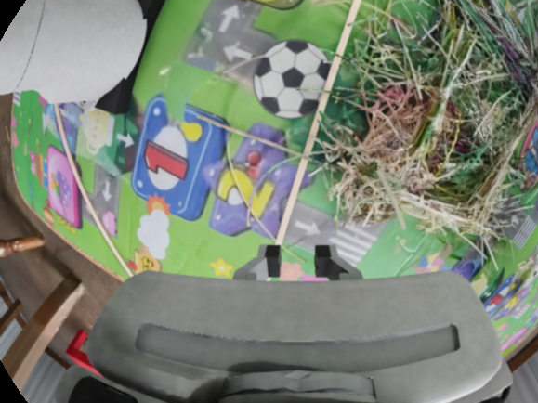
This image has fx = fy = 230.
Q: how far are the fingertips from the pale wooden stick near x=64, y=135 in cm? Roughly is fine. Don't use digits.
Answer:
Forty-three centimetres.
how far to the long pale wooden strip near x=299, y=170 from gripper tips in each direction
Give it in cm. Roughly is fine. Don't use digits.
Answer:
Right by zero centimetres, up by two centimetres and forward by twelve centimetres.
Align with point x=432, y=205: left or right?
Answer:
Right.
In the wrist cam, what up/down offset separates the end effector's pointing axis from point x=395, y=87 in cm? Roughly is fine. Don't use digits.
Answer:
Up by thirteen centimetres.
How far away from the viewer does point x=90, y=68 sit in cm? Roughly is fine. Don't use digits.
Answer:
Fourteen centimetres.
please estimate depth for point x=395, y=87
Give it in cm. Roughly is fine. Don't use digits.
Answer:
Twenty-two centimetres.
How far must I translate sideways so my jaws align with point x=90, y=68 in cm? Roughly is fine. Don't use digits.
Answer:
Left by twenty-one centimetres.
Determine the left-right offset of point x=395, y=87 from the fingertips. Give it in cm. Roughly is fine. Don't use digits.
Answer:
Right by eleven centimetres.
